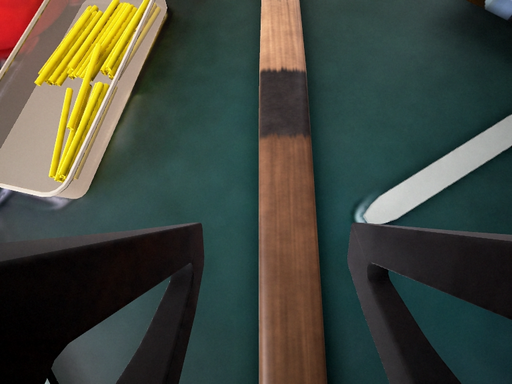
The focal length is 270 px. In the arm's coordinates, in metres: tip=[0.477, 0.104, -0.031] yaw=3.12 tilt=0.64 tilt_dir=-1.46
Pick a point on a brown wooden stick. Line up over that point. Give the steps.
Brown wooden stick: at (290, 278)
Spot straight below the gripper: (278, 252)
Error right in the image ≈ 0.004 m
Error up in the image ≈ -0.011 m
Image right, in the arm's axes = (cos(yaw), sin(yaw)) = (cos(3.12), sin(3.12)) = (-1.000, 0.022)
Image up, in the arm's axes = (-sin(yaw), cos(yaw)) = (-0.022, -1.000)
Move = error right · image right + error up · image up = 0.004 · (-1.000, 0.022) + (-0.011) · (-0.022, -1.000) = (-0.004, 0.011) m
Goal = tip + move = (0.477, 0.104) + (-0.004, 0.011) = (0.473, 0.115) m
Distance to move = √((-0.004)² + 0.011²) = 0.012 m
Lined up to begin with (within 0.02 m)? 0.012 < 0.02, so yes
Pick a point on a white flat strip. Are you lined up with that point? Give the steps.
White flat strip: at (463, 165)
Spot straight below the gripper: (278, 252)
Error right in the image ≈ 0.089 m
Error up in the image ≈ 0.041 m
Image right, in the arm's axes = (cos(yaw), sin(yaw)) = (cos(3.12), sin(3.12)) = (-1.000, 0.022)
Image up, in the arm's axes = (-sin(yaw), cos(yaw)) = (-0.022, -1.000)
Move = error right · image right + error up · image up = 0.089 · (-1.000, 0.022) + 0.041 · (-0.022, -1.000) = (-0.090, -0.039) m
Goal = tip + move = (0.477, 0.104) + (-0.090, -0.039) = (0.387, 0.065) m
Distance to move = √((-0.090)² + (-0.039)²) = 0.098 m
Lined up (within 0.02 m)? 0.098 ≥ 0.02, so no
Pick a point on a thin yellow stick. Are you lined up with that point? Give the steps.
Thin yellow stick: at (67, 101)
Spot straight below the gripper: (278, 252)
Error right in the image ≈ -0.126 m
Error up in the image ≈ 0.092 m
Image right, in the arm's axes = (cos(yaw), sin(yaw)) = (cos(3.12), sin(3.12)) = (-1.000, 0.022)
Image up, in the arm's axes = (-sin(yaw), cos(yaw)) = (-0.022, -1.000)
Move = error right · image right + error up · image up = -0.126 · (-1.000, 0.022) + 0.092 · (-0.022, -1.000) = (0.124, -0.095) m
Goal = tip + move = (0.477, 0.104) + (0.124, -0.095) = (0.601, 0.009) m
Distance to move = √(0.124² + (-0.095)²) = 0.156 m
Lined up (within 0.02 m)? 0.156 ≥ 0.02, so no
